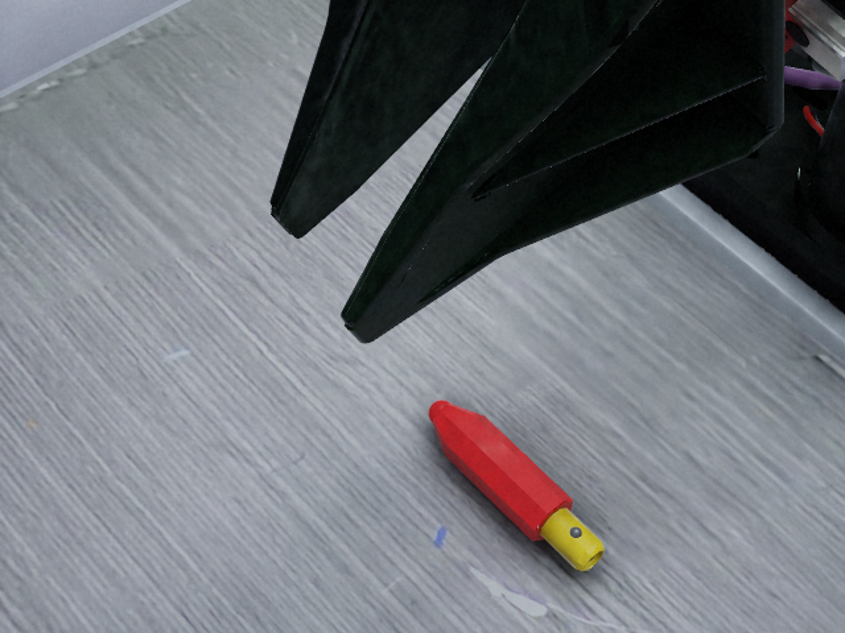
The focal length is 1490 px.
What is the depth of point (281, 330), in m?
0.524
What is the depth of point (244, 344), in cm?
51.9
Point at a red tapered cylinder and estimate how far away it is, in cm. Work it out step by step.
Pixel: (510, 466)
Edges: (432, 403), (596, 563)
Size in the image = sqrt((596 - 432)^2 + (563 - 403)^2) = 229 px
Actual size ≈ 7.5 cm
Depth = focal length * actual size / size in the image = 1490 * 7.5 / 229 = 48.8 cm
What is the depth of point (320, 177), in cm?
26.0
